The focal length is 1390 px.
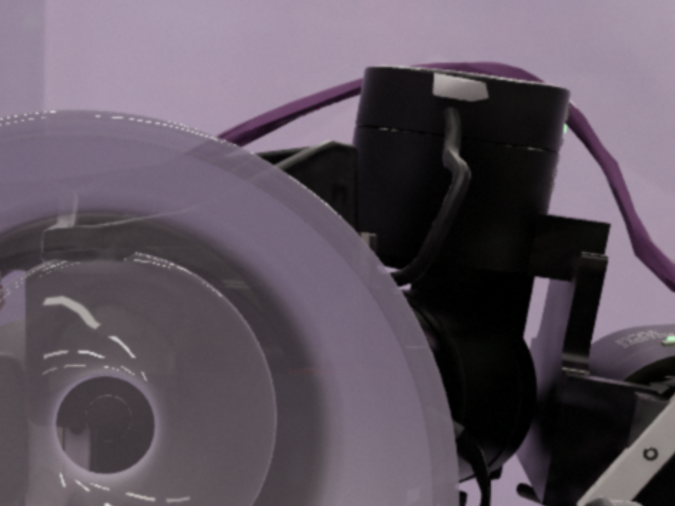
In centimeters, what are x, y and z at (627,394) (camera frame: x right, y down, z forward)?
(7.3, 3.6, 35.9)

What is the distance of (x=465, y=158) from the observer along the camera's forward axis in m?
0.369

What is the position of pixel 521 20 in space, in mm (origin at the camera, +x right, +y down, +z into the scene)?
(109, -139, 850)

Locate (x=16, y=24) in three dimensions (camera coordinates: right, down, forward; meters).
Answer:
(-0.227, -0.162, 0.971)

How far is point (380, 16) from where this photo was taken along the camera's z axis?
2.915 feet

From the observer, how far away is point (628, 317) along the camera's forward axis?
2.727 feet

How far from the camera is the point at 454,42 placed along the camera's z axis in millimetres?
869

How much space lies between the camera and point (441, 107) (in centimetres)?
36.9

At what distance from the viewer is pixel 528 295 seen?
0.409 meters

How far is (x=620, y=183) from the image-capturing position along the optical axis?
41.0cm

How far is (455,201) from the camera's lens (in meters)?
0.338

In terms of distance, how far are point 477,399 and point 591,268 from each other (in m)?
0.046

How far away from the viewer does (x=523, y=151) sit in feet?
1.224
